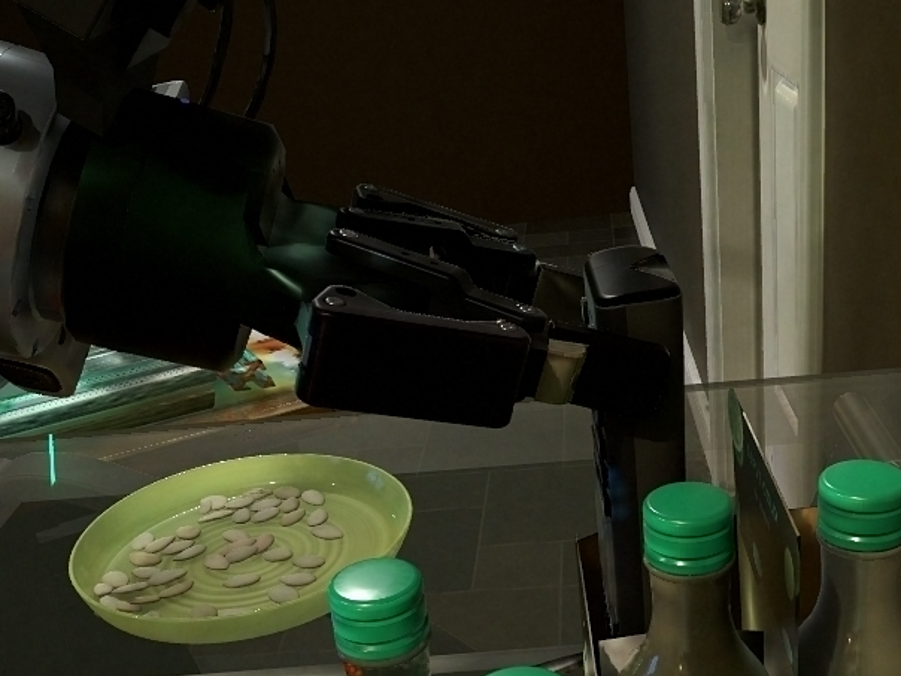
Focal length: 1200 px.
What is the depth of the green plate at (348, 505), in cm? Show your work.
Real size ~ 18.5 cm
Edges: (73, 586), (411, 511)
Size in the image = sqrt((411 - 73)**2 + (586 - 511)**2) = 346 px
Distance = focal length * real size / size in the image = 1200 * 18.5 / 346 = 64.2 cm
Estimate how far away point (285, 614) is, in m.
0.585
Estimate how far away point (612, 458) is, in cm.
37.3
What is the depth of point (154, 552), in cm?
67.9
